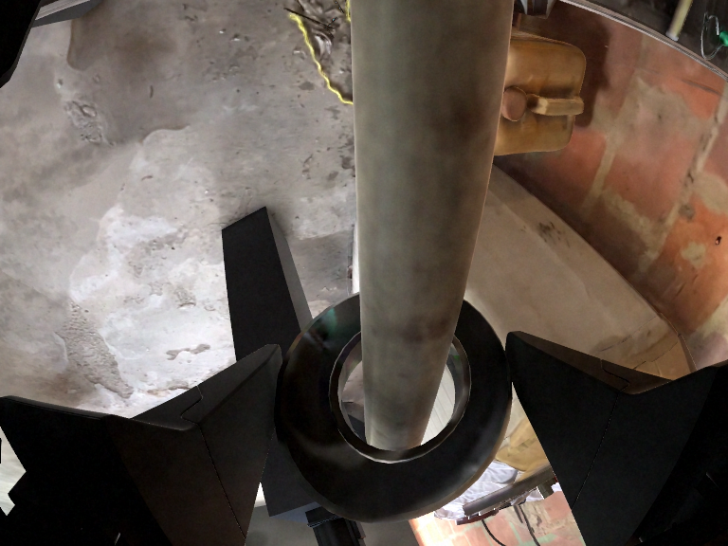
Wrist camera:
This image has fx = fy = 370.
Q: whats closer to the camera the long metal pipe at 449,75 or the spot at 563,135
A: The long metal pipe at 449,75.
Q: How far away from the viewer does the spot at 536,224 sit in inches?
A: Approximately 29.5 inches.
Q: depth of the spot at 300,450
Report lengths in inches.
A: Approximately 3.4 inches.
Q: Figure out whether the spot at 516,263 or the thick ring at 351,464 is nearer the camera.
A: The thick ring at 351,464.
Q: dist the spot at 495,384 to the long metal pipe at 449,75 in inches?
A: Approximately 3.5 inches.
Q: How far away from the viewer does the spot at 309,394 sit in inches?
A: Approximately 3.8 inches.
Q: how far away is the spot at 336,502 from the camera in this shot
Report lengths in inches.
A: Approximately 3.1 inches.
